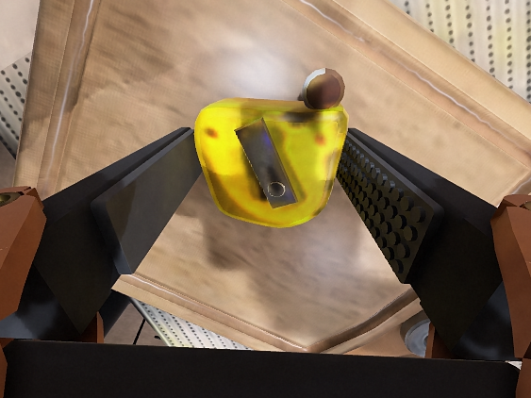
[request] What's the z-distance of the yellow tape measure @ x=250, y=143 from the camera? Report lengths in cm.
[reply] 8.1
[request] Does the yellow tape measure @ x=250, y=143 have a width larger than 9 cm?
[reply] No.
